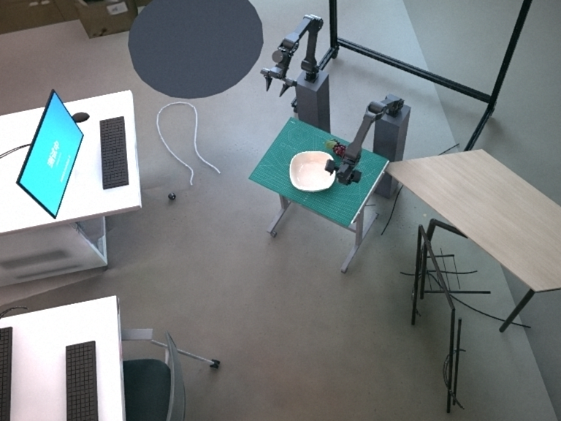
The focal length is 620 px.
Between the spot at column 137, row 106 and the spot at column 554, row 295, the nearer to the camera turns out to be the spot at column 554, row 295.
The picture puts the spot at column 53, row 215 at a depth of 315 cm.
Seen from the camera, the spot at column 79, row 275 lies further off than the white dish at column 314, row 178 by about 68 cm.
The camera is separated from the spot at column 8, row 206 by 331 cm.
